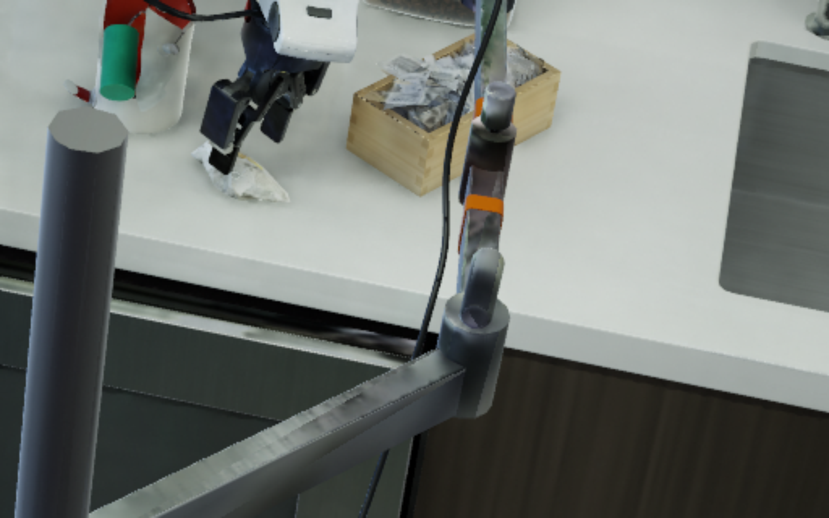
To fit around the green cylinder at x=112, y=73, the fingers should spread 0.03 meters.
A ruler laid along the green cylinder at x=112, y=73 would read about 0.07 meters.
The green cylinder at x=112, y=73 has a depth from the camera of 2.69 meters.
